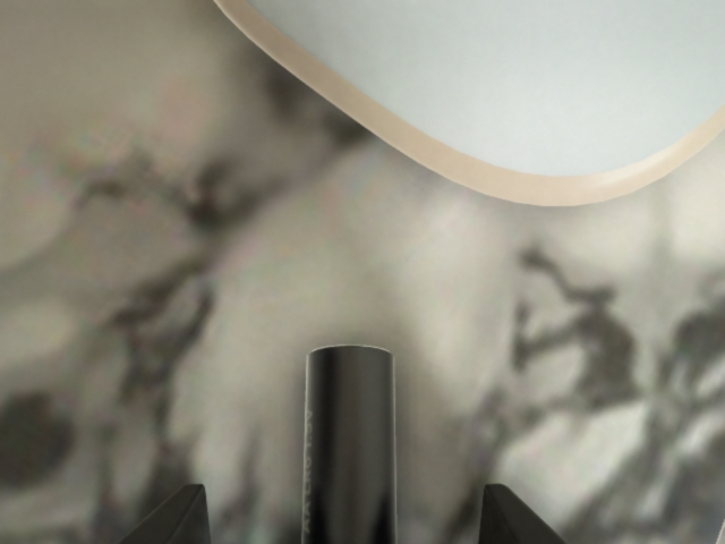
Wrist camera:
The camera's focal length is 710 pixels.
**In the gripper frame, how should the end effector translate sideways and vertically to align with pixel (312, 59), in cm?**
0.5 to the left and 6.2 up

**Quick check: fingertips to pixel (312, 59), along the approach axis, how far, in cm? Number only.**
3.7

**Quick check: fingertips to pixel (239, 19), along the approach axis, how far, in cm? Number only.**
4.5

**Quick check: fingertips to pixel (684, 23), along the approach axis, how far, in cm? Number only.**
2.4

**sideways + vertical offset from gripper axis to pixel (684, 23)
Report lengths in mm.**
49 to the right and 68 up

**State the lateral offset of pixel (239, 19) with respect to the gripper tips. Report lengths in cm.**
1.8 to the left

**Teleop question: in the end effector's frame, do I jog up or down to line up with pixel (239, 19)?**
up

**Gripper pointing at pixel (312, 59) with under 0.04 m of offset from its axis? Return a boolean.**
False

